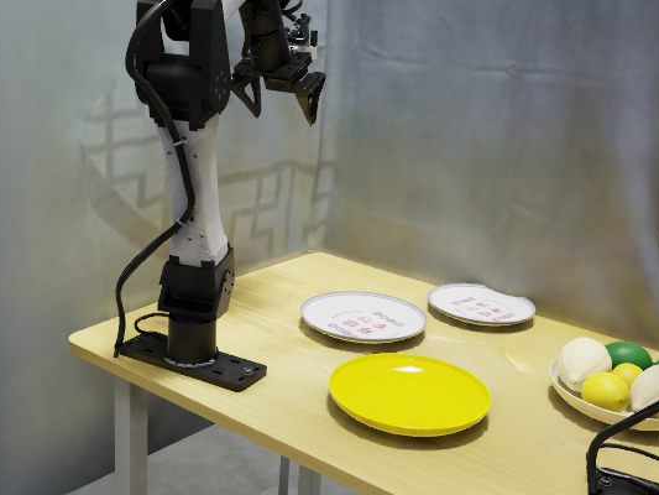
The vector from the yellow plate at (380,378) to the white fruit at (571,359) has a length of 24.9 cm.
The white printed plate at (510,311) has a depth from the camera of 130.8 cm.
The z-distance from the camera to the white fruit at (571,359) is 100.0 cm.
